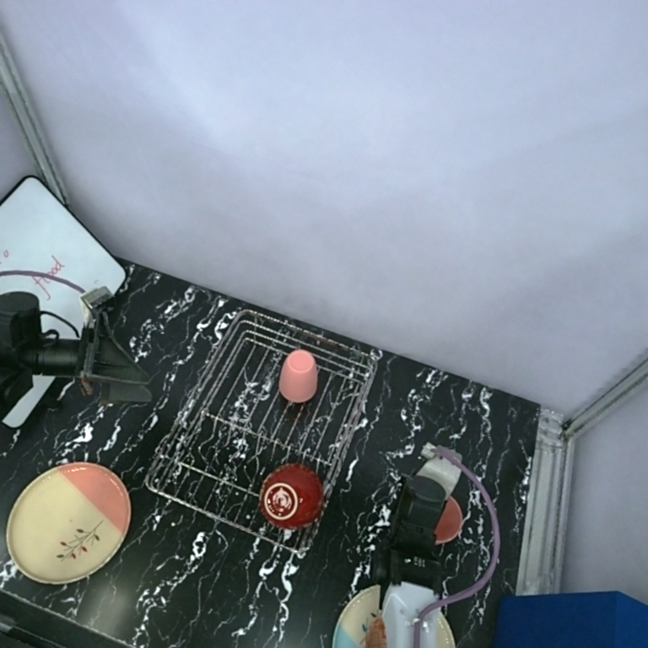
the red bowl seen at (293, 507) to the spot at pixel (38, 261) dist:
0.692 metres.
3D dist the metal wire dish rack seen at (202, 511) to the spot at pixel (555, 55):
0.840 metres.
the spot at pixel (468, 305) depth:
1.086 metres.
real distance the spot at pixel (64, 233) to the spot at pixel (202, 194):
0.323 metres.
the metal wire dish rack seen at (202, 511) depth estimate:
0.935 metres.
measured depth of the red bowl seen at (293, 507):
0.952 metres.
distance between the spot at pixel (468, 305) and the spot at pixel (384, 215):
0.264 metres.
